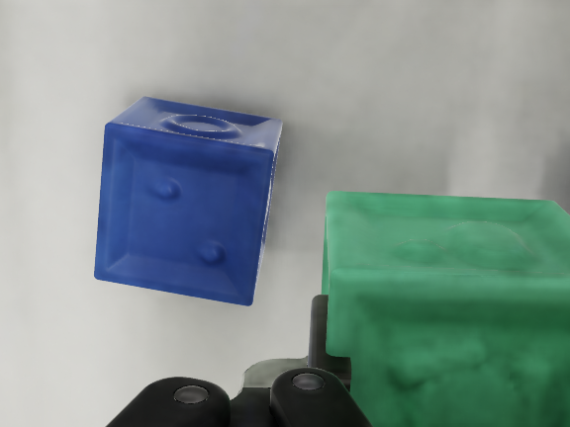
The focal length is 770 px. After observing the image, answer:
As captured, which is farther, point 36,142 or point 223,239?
point 36,142

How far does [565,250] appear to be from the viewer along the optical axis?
0.151 m

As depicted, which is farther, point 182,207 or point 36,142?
point 36,142

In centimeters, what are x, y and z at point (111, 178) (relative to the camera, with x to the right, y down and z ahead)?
(-5.5, -1.1, 24.7)

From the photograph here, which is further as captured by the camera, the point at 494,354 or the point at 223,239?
the point at 223,239

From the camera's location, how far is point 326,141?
11.57 inches

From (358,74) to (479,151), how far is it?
0.178 ft

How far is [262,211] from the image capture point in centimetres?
24.7

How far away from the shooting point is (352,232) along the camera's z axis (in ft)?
0.502

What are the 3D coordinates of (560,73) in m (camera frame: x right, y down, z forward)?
(0.101, -0.051, 0.281)

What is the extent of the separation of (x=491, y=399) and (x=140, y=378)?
21.7cm

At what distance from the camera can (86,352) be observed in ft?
1.071

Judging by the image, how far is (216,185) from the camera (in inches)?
9.76

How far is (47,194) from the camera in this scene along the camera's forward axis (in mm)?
306

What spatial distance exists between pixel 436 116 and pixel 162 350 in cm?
14.7

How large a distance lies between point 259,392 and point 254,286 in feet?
0.413

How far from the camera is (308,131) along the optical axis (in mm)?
293

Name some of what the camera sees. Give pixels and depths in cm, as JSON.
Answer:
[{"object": "blue block", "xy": [180, 156], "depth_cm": 24.4}]
